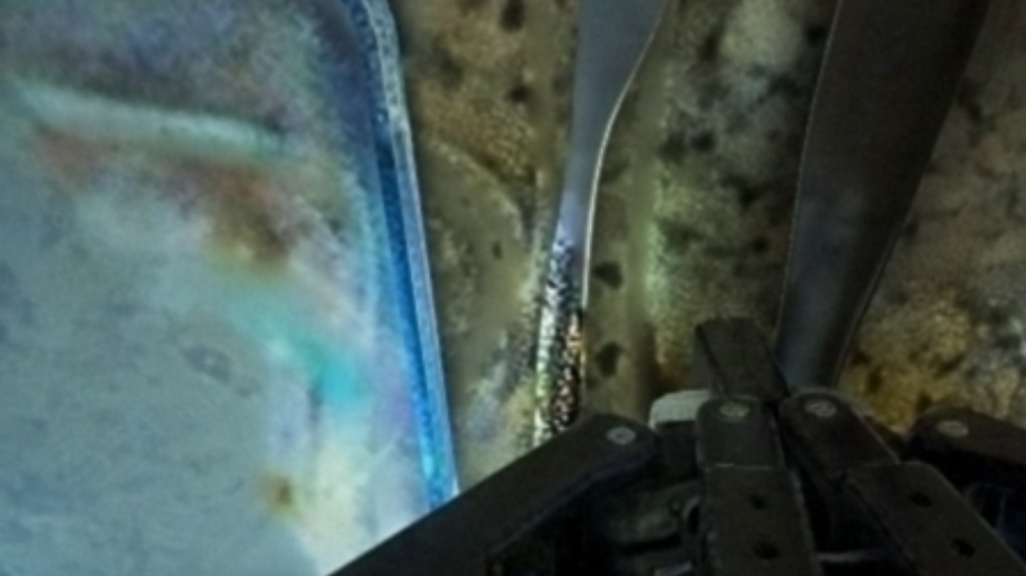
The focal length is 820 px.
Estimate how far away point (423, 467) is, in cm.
19.1
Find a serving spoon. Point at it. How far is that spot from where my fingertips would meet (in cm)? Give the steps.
Where the fingertips would meet: at (723, 360), depth: about 17.1 cm
Serving spoon: at (864, 106), depth: about 15.2 cm
Ahead = object depth - fingertip depth = 15.2 - 17.1 = -1.9 cm
Right of the fingertips: about 2.3 cm
Down from the fingertips: about -4.7 cm
Total distance = sqrt(ahead^2 + right^2 + down^2) = sqrt((-1.9)^2 + 2.3^2 + (-4.7)^2) = 5.6 cm
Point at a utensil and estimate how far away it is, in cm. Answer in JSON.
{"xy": [606, 83], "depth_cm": 16.2}
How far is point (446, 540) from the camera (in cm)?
9.7
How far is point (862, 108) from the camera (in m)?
0.152
